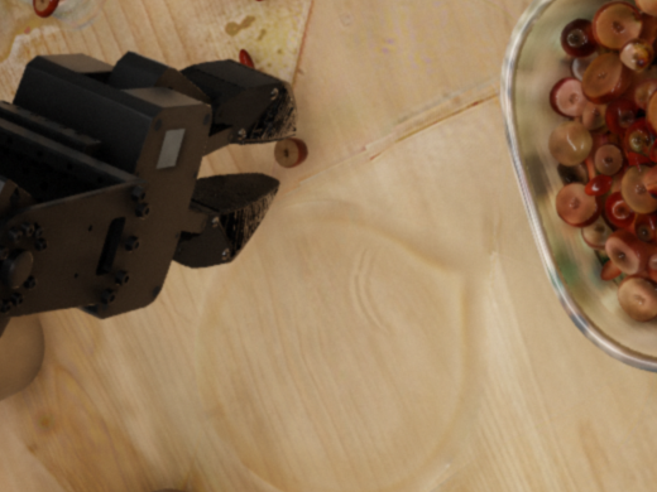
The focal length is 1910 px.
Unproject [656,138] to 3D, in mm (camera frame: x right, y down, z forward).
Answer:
(108, -36, 629)

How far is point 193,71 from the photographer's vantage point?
2.421ft

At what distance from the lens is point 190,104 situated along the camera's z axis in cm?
66.5

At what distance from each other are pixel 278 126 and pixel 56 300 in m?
0.20

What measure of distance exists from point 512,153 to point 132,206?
131mm

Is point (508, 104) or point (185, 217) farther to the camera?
point (185, 217)

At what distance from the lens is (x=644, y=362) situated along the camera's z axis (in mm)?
638

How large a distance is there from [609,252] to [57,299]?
0.19 m

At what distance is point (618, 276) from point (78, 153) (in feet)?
0.62

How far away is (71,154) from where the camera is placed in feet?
2.05

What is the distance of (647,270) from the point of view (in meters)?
0.64

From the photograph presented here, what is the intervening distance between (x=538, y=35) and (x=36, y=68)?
17.3 centimetres

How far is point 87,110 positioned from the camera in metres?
0.65

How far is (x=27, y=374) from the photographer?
0.88 m

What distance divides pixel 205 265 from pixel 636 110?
0.20 m

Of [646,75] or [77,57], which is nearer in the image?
[646,75]

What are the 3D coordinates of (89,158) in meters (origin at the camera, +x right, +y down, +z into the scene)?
(-0.079, -0.029, 0.627)

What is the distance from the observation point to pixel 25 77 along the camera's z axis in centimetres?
66.1

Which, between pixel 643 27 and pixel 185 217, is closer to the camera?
pixel 643 27

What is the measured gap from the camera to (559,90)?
65.1cm

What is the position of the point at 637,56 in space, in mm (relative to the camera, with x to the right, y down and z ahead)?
(103, -63, 633)
